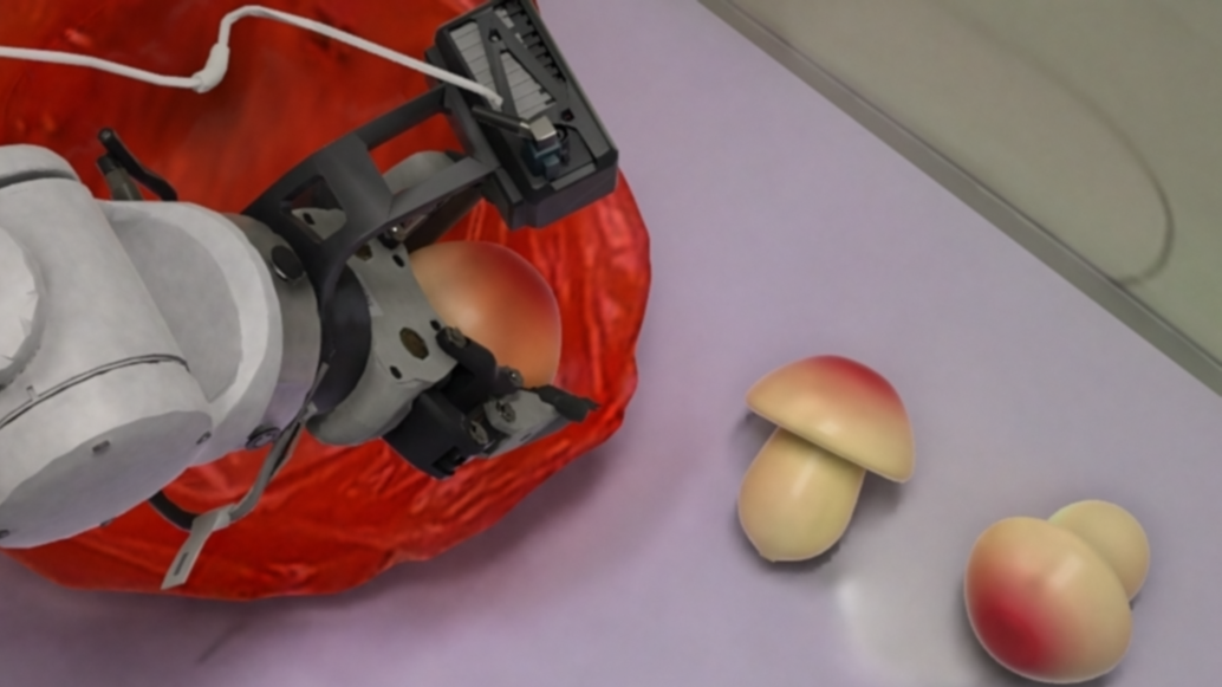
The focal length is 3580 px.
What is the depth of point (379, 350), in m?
1.150
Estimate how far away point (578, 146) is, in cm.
111.0
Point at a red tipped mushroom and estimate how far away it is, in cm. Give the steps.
Pixel: (1027, 578)
Endpoints: (969, 616), (1146, 576)
Size in the image = √((1146 - 969)² + (616 - 576)²) = 181 px
Physical size ≈ 6.8 cm
Depth = focal length · physical size / size in the image = 3580 · 6.8 / 181 = 134.5 cm
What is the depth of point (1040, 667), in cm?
129.2
